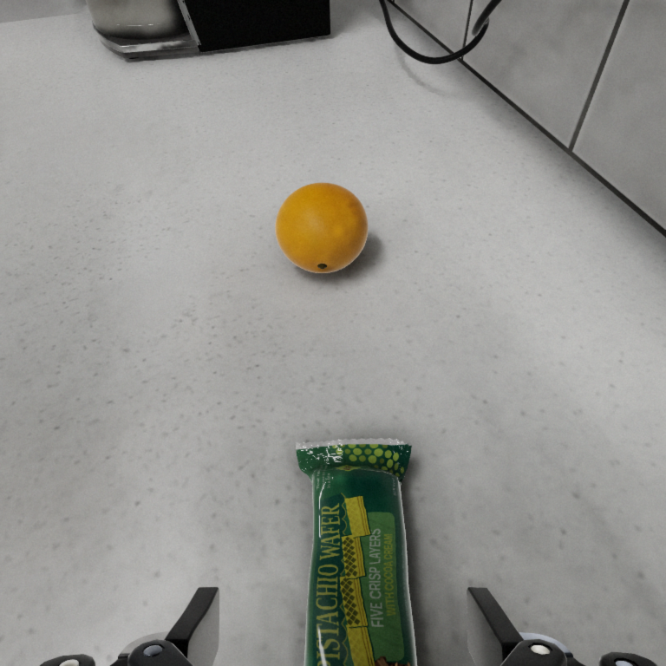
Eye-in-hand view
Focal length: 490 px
[request] How far is it from the green packet at (351, 622) over to the black power cord at (481, 24), in millimeters?
[reply] 402 mm
[request] Which is the more faraway one, the black power cord at (481, 24) or point (268, 323)?
[reply] the black power cord at (481, 24)
[request] From where the camera stands, is point (509, 353) or point (55, 275) closer?
[reply] point (509, 353)
[request] Depth estimate for the orange fruit at (328, 219), please. In millimeters, please.
[reply] 298 mm
[request] What depth would a depth sensor at the camera report for the green packet at (351, 622), in millimeters?
[reply] 183 mm
